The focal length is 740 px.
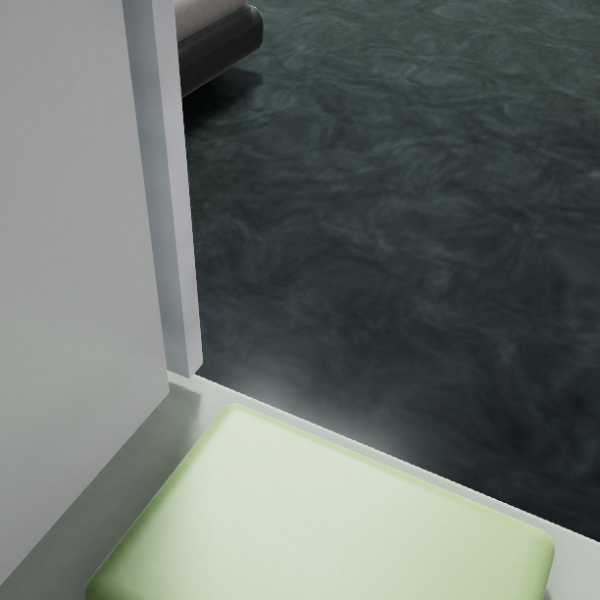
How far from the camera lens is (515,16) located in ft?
4.45

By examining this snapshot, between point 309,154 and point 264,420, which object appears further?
point 309,154

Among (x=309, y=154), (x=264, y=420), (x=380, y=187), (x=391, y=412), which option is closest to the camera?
(x=264, y=420)

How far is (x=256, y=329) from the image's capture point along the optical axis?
2.258 feet

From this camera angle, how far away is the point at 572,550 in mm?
376

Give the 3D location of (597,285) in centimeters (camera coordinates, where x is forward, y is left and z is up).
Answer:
(75.3, -29.9, 1.4)

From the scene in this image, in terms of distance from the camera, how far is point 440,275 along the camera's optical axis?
0.76 meters

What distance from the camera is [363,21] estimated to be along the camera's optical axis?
1322mm

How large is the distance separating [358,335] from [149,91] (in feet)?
1.33

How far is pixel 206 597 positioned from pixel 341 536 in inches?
2.61

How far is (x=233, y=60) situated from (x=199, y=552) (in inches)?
33.29

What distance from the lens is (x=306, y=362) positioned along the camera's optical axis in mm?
658

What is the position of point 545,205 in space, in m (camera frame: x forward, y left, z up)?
(0.865, -0.285, 0.110)

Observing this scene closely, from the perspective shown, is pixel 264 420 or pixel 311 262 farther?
pixel 311 262

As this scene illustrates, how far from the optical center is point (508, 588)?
0.32 m

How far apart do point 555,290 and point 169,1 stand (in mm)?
552

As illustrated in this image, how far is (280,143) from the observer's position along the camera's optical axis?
965mm

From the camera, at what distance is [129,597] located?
1.034ft

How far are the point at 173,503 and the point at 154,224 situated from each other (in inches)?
5.37

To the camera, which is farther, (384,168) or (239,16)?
(239,16)

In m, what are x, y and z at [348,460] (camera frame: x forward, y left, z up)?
(0.374, -0.024, -0.080)

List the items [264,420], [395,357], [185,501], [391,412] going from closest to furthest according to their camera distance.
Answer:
[185,501], [264,420], [391,412], [395,357]

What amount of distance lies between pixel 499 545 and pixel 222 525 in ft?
0.41
